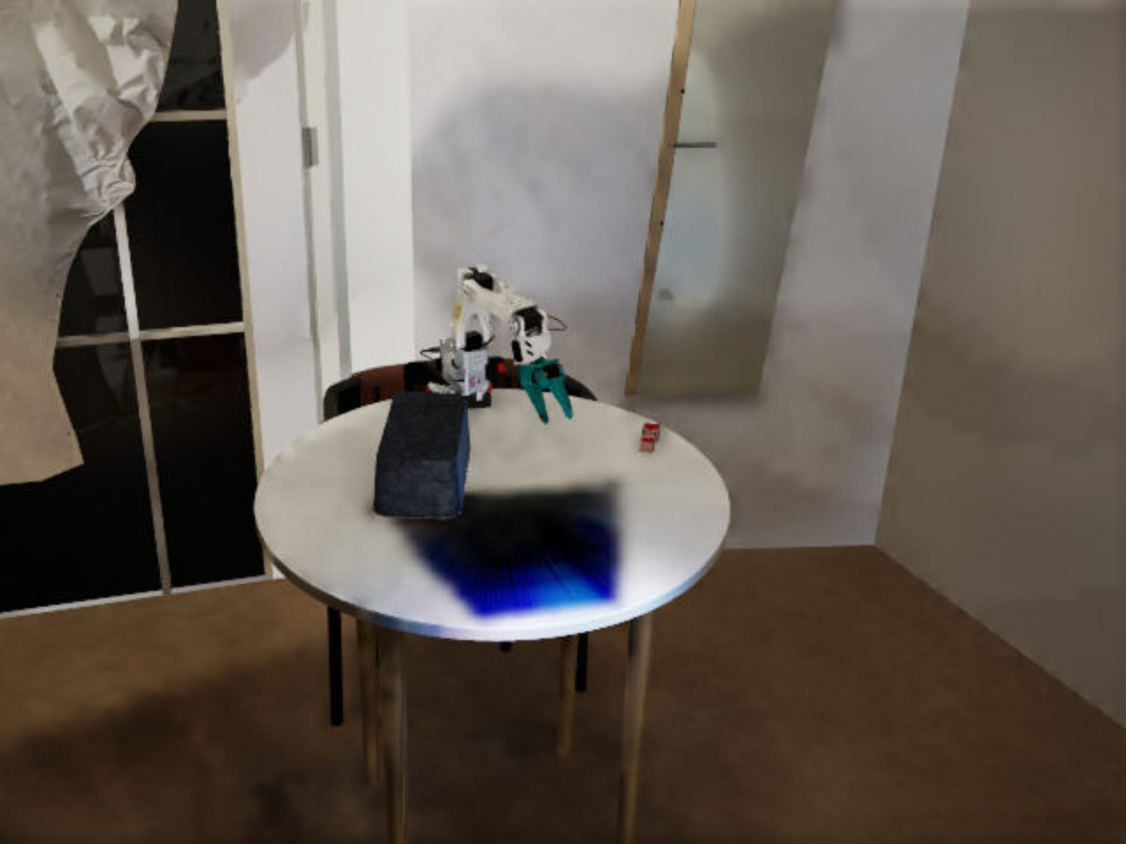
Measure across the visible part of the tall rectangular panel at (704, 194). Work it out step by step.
True span ≈ 32.7 cm
Edges: (654, 187), (796, 207)
Apparent span = √((796 − 654)² + (207 − 187)²) = 143 px
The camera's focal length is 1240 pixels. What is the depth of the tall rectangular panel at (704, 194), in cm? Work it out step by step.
Depth = focal length × true span / apparent span = 1240 × 32.7 / 143 = 283.6 cm
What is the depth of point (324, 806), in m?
2.322
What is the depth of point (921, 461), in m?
3.010
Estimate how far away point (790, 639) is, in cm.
284.5
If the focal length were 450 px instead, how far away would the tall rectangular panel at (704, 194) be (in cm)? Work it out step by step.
Depth = focal length × true span / apparent span = 450 × 32.7 / 143 = 102.9 cm
